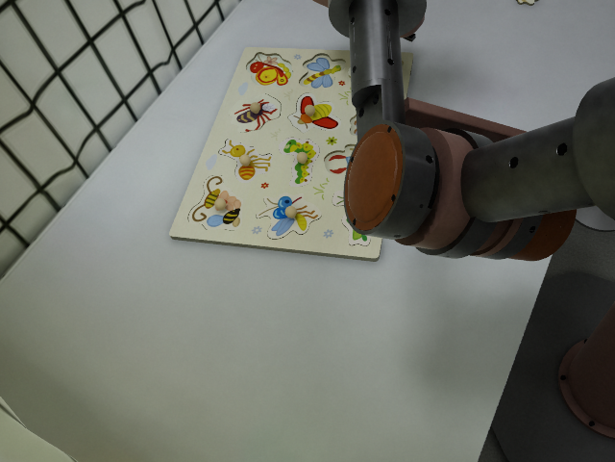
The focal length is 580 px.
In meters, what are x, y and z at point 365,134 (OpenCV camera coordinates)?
(0.033, -0.054, 0.324)

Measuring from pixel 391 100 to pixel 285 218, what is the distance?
30.6 centimetres

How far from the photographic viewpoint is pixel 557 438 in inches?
44.60

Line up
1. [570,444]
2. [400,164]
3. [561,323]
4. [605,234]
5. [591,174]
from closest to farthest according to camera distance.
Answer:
1. [591,174]
2. [400,164]
3. [570,444]
4. [561,323]
5. [605,234]

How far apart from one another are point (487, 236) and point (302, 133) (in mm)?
393

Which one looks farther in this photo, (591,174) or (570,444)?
(570,444)

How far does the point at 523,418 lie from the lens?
1162mm

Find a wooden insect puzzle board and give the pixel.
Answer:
(269, 70)

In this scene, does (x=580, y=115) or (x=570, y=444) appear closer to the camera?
(x=580, y=115)

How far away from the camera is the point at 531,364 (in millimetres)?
1217

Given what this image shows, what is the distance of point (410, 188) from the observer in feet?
0.936

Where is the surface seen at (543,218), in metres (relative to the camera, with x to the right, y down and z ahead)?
(0.132, -0.007, 0.323)

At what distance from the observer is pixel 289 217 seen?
0.600 m

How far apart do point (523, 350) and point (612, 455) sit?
0.249m

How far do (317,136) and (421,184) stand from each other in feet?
1.276

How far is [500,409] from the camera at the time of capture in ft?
3.860

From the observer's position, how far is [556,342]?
1.235 m

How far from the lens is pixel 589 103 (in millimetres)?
221
